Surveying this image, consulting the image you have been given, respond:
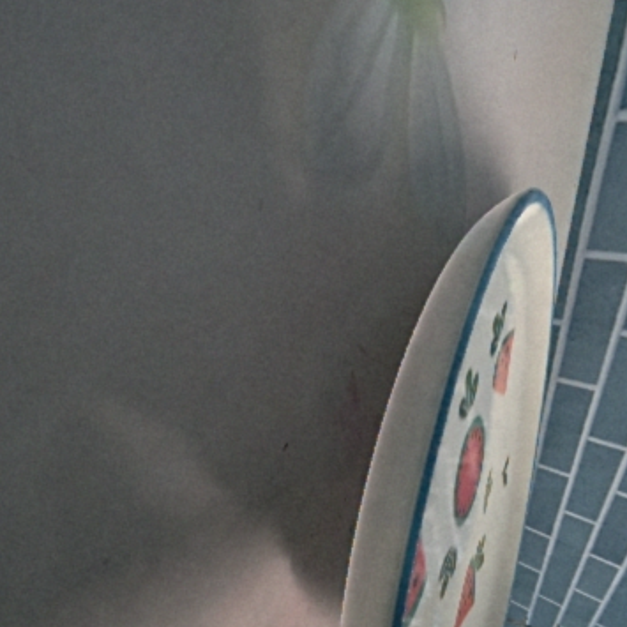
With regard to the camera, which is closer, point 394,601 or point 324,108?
point 394,601

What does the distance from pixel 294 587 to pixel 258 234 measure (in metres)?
0.096

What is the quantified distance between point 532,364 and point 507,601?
0.128 meters

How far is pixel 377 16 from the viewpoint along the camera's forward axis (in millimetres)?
101

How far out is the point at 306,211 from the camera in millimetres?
91

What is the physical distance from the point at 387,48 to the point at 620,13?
10.39 inches

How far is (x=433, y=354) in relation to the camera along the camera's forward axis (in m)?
0.066

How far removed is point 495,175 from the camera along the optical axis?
168mm

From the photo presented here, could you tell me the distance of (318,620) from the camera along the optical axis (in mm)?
117

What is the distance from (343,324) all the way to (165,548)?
0.064 metres

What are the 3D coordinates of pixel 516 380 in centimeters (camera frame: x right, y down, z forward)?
(10.6, 3.9, 19.5)

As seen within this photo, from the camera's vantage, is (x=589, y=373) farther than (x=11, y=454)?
Yes

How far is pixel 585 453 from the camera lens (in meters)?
0.379

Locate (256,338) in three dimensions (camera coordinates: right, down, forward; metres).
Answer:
(-0.010, 0.008, 0.084)

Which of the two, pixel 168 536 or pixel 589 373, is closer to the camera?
pixel 168 536

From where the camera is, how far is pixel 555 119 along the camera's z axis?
214 mm

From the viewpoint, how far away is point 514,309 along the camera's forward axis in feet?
0.554

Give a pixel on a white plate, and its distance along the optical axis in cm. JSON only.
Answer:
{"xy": [438, 564], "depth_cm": 11.2}
